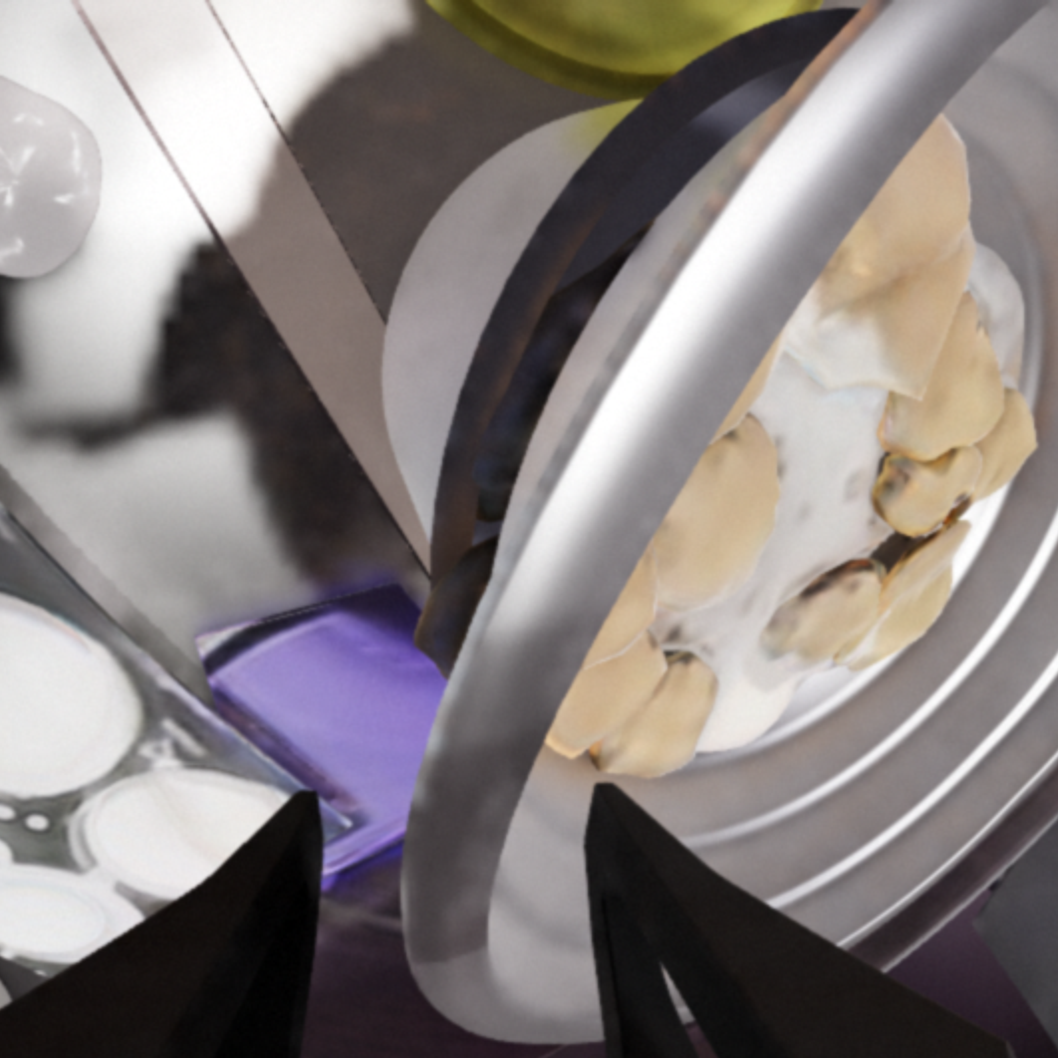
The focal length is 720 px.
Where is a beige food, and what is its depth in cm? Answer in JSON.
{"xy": [668, 738], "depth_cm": 24.8}
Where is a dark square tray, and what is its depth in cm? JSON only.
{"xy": [2, 811], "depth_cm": 32.5}
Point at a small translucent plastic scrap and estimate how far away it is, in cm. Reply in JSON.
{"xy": [8, 186], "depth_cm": 19.7}
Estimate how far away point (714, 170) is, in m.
0.098
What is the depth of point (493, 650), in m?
0.067
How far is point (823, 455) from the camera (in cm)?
21.5
